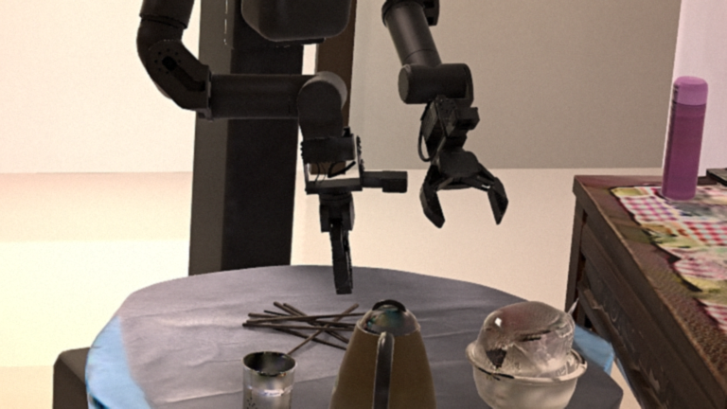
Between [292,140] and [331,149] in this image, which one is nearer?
[331,149]

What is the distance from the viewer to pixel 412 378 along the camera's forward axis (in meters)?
3.500

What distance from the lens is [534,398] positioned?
366.0 cm

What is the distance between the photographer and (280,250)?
4422 mm

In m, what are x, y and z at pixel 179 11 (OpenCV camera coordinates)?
(-0.310, -0.325, 3.886)

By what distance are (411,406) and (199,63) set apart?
71.7 centimetres

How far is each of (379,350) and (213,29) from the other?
1060 mm

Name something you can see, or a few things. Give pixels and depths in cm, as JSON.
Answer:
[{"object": "brown chopstick", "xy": [258, 321], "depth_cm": 396.3}, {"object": "purple bottle", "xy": [686, 178], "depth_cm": 410.8}]

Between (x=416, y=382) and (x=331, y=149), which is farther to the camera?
(x=331, y=149)

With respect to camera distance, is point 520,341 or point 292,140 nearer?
point 520,341

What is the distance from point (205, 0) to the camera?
14.146ft

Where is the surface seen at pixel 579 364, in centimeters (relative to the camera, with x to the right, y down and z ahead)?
(34.9, 25.7, 371.6)

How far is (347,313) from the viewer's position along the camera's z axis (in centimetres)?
397.8

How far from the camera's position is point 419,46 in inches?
169.79

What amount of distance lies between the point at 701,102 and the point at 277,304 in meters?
0.827

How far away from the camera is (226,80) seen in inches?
151.77

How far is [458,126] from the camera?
4129 millimetres

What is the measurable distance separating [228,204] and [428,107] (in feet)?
1.382
